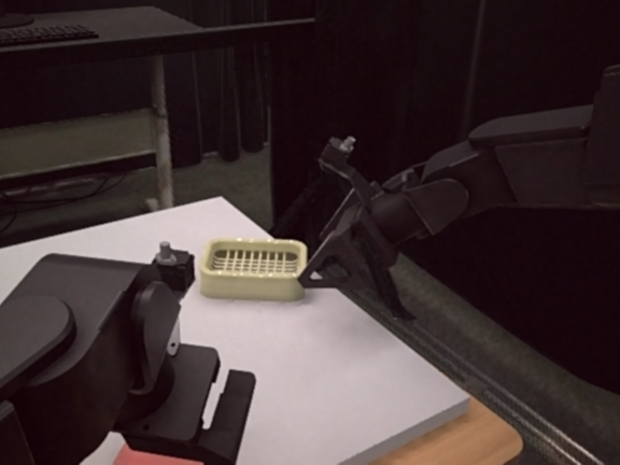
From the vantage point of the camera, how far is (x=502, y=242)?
1.776 m

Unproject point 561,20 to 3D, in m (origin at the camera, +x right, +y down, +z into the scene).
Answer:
(0.572, -0.482, 1.514)

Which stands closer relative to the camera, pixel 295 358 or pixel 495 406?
pixel 295 358

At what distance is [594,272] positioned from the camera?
1554mm

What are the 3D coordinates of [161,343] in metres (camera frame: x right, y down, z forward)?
(-0.082, 0.062, 0.360)

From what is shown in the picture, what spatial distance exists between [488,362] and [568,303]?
0.247 metres

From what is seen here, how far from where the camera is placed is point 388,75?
6.763 feet

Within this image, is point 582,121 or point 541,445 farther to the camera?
point 541,445

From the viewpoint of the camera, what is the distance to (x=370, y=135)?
2.150 metres

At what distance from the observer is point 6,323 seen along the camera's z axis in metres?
0.287

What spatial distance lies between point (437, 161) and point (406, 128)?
4.547 ft

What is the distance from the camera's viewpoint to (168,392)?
15.99 inches

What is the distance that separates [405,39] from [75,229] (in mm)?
1250

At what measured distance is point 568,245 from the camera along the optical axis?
1.599 m

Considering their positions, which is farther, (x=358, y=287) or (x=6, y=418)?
(x=358, y=287)

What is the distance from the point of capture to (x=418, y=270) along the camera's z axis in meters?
2.070

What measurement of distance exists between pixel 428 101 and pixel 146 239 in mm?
1275

